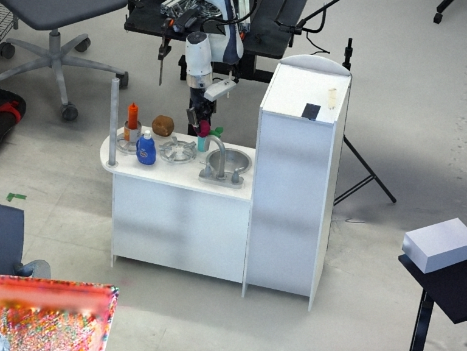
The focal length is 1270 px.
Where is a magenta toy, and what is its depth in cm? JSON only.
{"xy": [207, 132], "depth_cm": 447.4}
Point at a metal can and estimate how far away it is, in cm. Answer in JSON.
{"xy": [136, 135], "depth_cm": 454.4}
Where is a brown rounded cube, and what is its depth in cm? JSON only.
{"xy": [165, 124], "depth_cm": 459.6}
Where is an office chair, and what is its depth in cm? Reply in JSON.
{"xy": [30, 11], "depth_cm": 524.3}
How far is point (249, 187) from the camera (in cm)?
443.3
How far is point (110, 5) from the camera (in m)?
5.360
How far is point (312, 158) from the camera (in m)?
4.230
